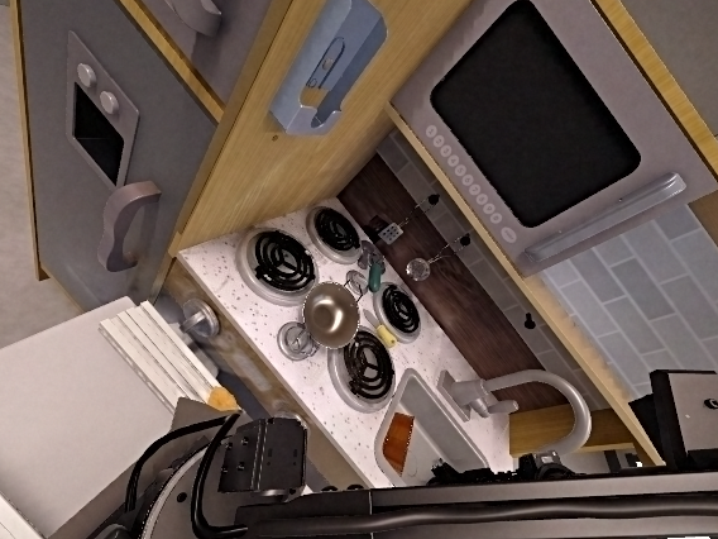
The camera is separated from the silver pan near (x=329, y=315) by 0.425 m.
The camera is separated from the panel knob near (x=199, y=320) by 0.338 m.
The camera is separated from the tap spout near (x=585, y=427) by 0.394 m.
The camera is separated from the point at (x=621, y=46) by 0.271 m.
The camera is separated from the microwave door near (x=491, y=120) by 0.342 m.
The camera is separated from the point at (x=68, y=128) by 0.346 m.
